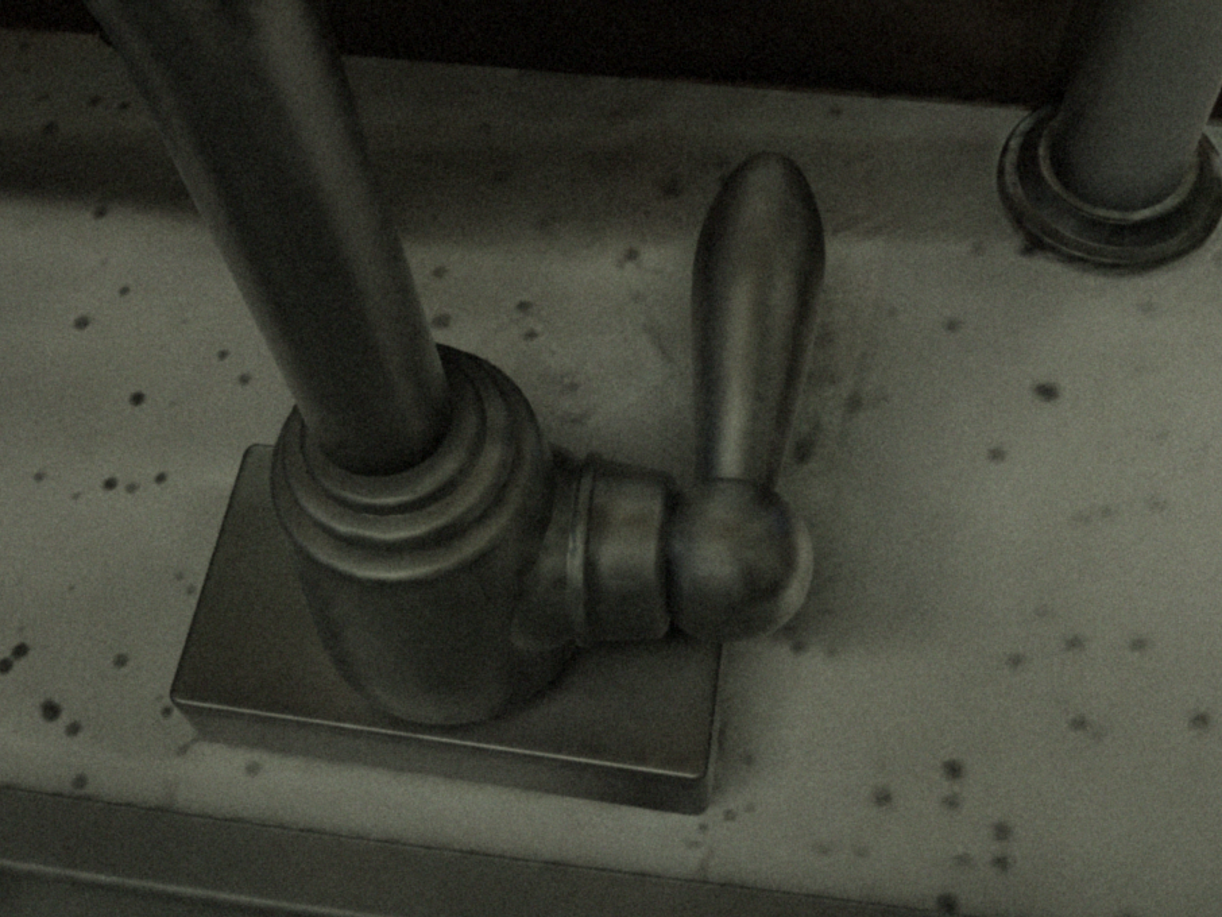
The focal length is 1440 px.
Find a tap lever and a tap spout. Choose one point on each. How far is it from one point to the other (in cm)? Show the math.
Tap lever: pixel (731, 522), depth ~ 20.6 cm
Tap spout: pixel (247, 135), depth ~ 13.0 cm
Gap in the image plane ~ 6.1 cm
Depth gap = 20.6 - 13.0 = 7.6 cm
Straight-line distance = sqrt(gap in the image plane**2 + depth gap**2) = sqrt(6.1**2 + 7.6**2) = 9.7 cm
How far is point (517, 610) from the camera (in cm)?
20.6
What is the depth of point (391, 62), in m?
0.324
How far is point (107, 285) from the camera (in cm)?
29.9
